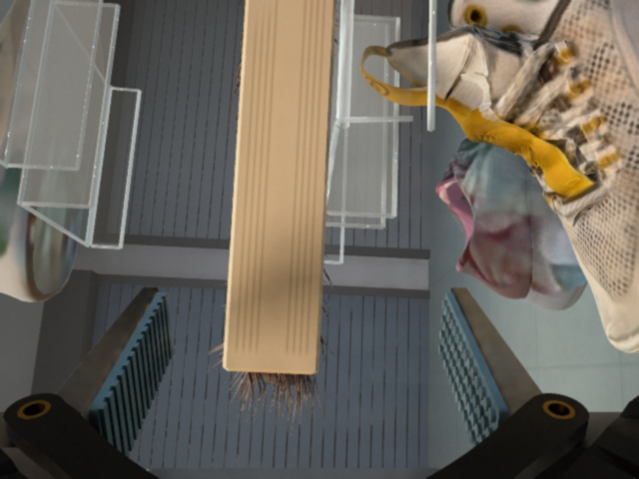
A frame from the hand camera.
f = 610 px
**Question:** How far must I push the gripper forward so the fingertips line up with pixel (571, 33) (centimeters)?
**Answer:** 7.8cm

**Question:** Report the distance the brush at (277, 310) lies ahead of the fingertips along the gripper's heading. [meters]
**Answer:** 0.006m

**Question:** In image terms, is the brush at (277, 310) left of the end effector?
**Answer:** Yes

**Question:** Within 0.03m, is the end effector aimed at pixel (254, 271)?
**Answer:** Yes

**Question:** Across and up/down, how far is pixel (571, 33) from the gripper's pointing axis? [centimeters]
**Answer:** Right: 10.6cm, up: 8.3cm

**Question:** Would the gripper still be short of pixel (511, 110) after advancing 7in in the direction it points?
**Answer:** No

